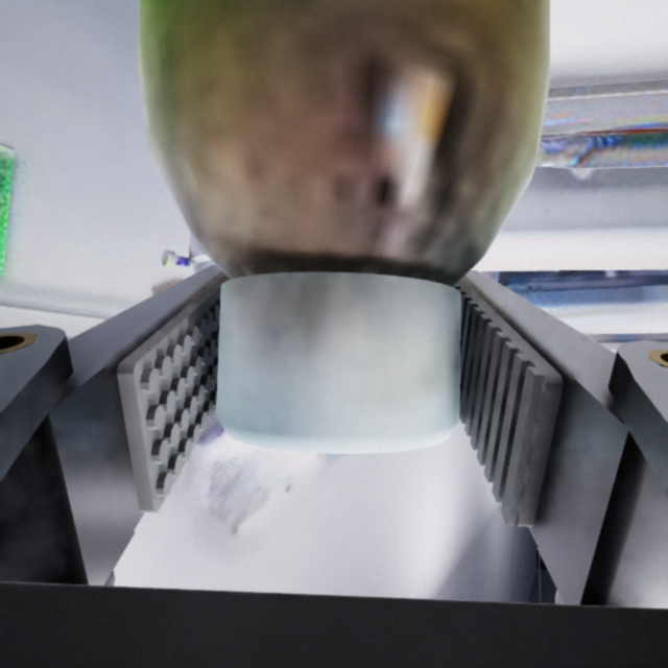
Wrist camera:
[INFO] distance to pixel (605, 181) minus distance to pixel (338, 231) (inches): 10.6
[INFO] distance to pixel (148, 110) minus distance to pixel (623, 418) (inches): 1.1
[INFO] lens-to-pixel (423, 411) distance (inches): 2.6
